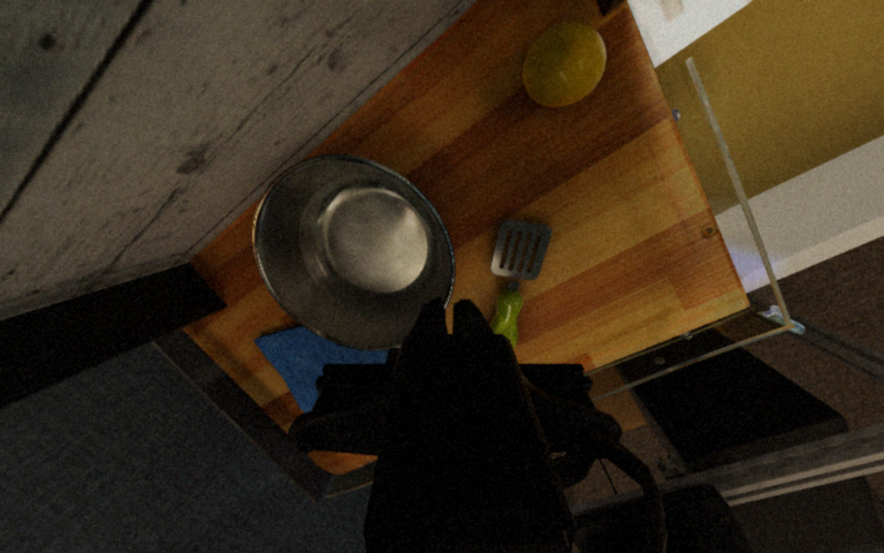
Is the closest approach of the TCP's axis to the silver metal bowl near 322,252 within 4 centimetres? no
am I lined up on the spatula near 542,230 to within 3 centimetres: no
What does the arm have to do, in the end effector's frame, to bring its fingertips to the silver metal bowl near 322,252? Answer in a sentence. The gripper should go 9.1 centimetres to the left, 1.0 centimetres up and 7.5 centimetres forward.
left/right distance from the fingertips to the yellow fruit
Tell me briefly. Around 5.2 centimetres to the right.
